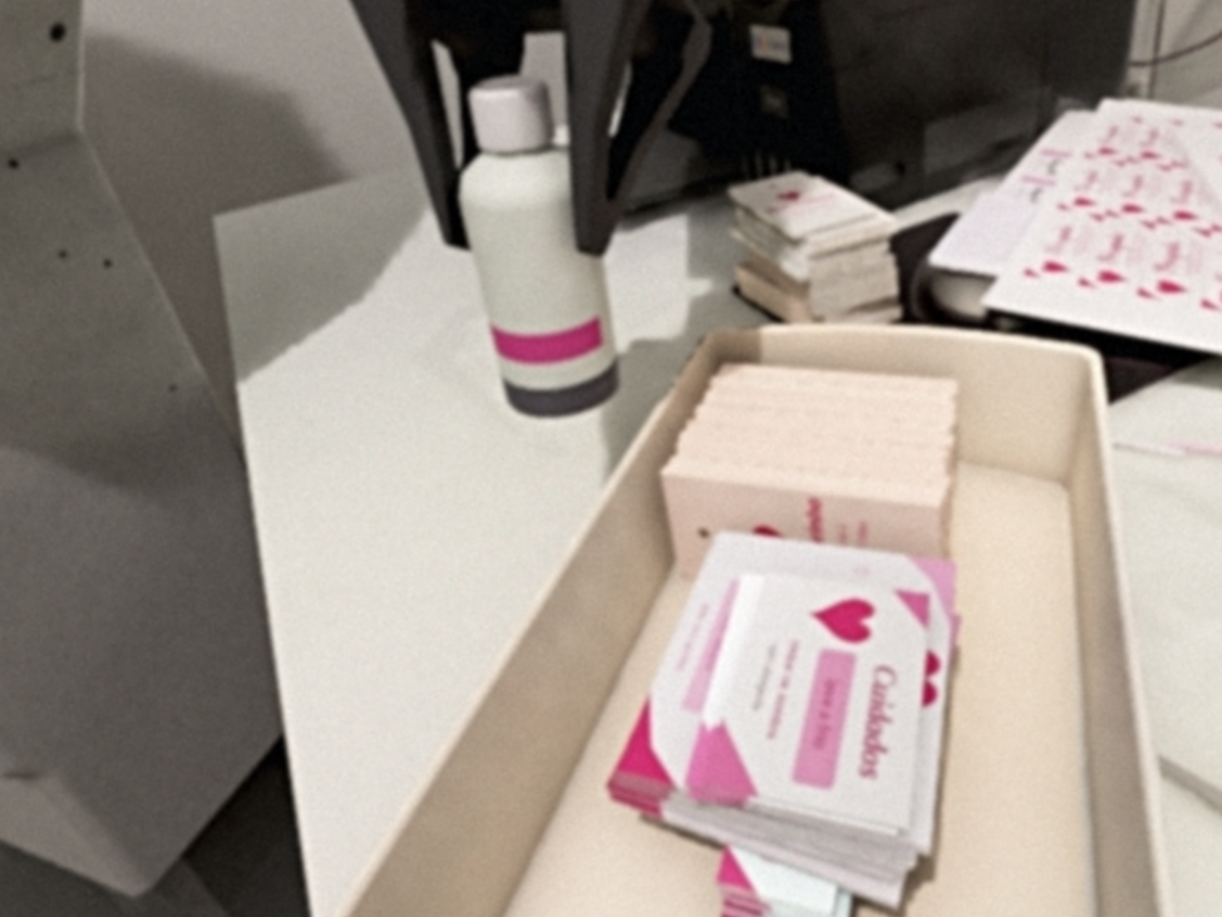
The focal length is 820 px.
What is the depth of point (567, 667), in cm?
22.7
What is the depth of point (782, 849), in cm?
18.5
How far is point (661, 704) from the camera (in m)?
0.204
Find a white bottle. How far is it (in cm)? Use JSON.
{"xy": [560, 287], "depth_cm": 23.0}
